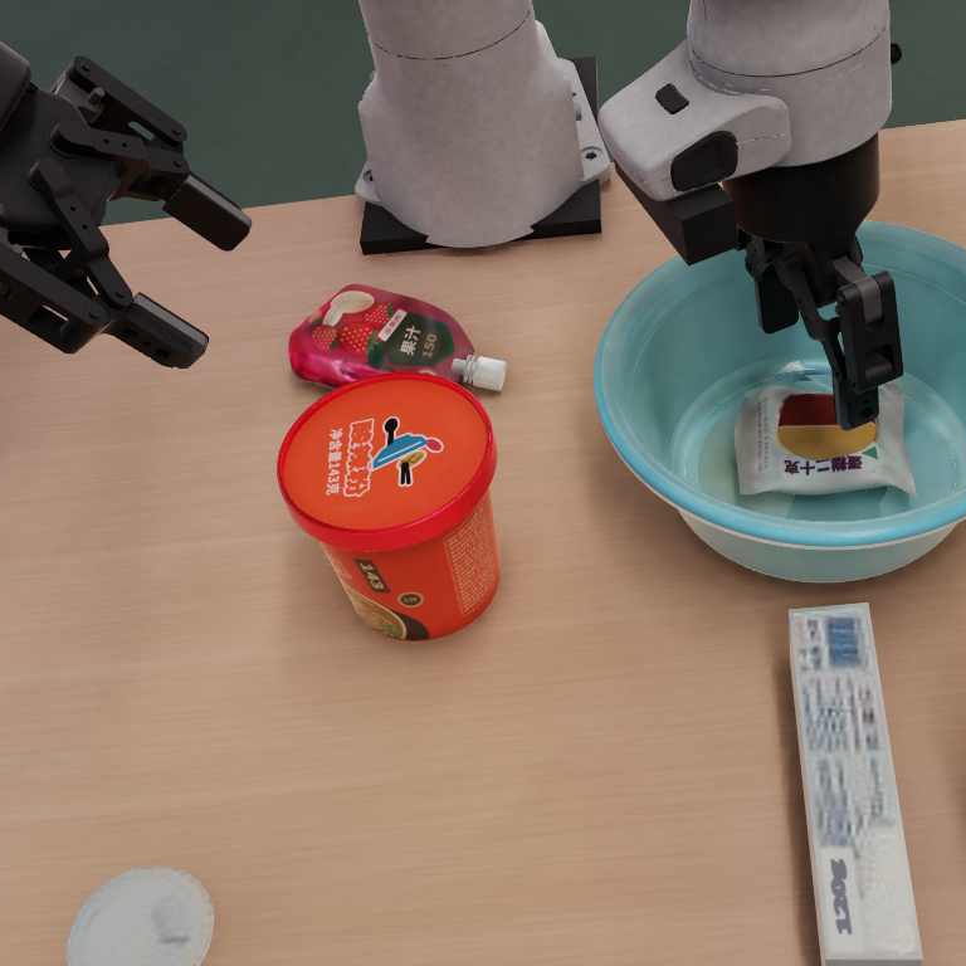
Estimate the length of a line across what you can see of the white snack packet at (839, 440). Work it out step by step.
True size ~ 9.5 cm
Edges: (734, 442), (903, 440)
Size in the image = sqrt((903 - 734)**2 + (442 - 440)**2) = 169 px
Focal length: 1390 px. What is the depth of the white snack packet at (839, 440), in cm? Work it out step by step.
Depth = focal length * true size / size in the image = 1390 * 9.5 / 169 = 78.1 cm
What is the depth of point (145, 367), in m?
0.944
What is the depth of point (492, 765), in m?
0.713
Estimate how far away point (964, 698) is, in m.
0.705
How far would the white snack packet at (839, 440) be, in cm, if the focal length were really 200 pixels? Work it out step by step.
Depth = focal length * true size / size in the image = 200 * 9.5 / 169 = 11.2 cm
